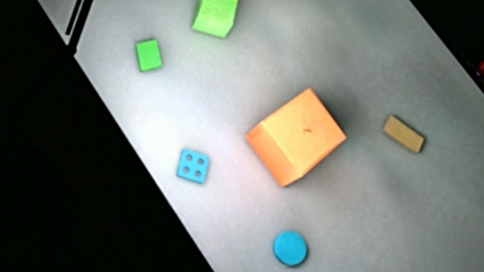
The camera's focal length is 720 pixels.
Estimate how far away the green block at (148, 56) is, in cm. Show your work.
Physical size ≈ 4.9 cm
Edge pixels: (145, 41), (151, 69)
Size in pixels = √((151 − 145)² + (69 − 41)²) = 29 px
Distance from the camera = focal length × physical size / size in pixels = 720 × 4.9 / 29 = 121.7 cm
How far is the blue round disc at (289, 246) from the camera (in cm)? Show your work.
Physical size ≈ 5.2 cm
Edge pixels: (289, 231), (289, 265)
Size in pixels = 265 − 231 = 34 px
Distance from the camera = focal length × physical size / size in pixels = 720 × 5.2 / 34 = 110.1 cm
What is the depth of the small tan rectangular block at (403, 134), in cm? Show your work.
Physical size ≈ 6.9 cm
Edge pixels: (386, 122), (421, 146)
Size in pixels = √((421 − 386)² + (146 − 122)²) = 42 px
Distance from the camera = focal length × physical size / size in pixels = 720 × 6.9 / 42 = 118.3 cm
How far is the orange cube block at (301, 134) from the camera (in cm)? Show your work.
Physical size ≈ 13.6 cm
Edge pixels: (263, 162), (329, 114)
Size in pixels = √((329 − 263)² + (162 − 114)²) = 82 px
Distance from the camera = focal length × physical size / size in pixels = 720 × 13.6 / 82 = 119.4 cm
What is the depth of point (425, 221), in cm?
119.9
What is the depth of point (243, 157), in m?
1.193
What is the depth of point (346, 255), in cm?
115.8
